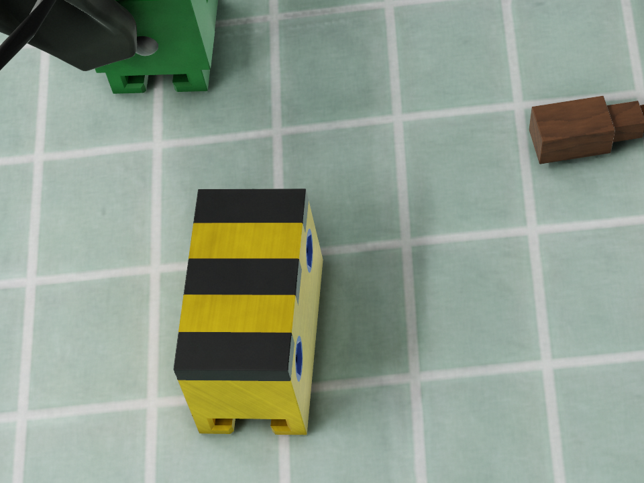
Say the depth of the yellow black striped block at 264,341. Answer in cm. Spell it out.
Answer:
fifty-one centimetres
i need the depth for pixel 466,51
Answer in cm. Spell it out.
Answer:
sixty-one centimetres
What's the as-the-crow-flies distance from pixel 503,445 to the dark brown peg at 575,139 in cm? Spell it out.
Answer:
ten centimetres
Where along the depth axis is the dark brown peg at 575,139, counting from the camera in cm? Spell it out.
Answer:
fifty-seven centimetres
How far into the scene is pixel 581,247, counting from the camera in cm? Spell it out.
Answer:
fifty-six centimetres
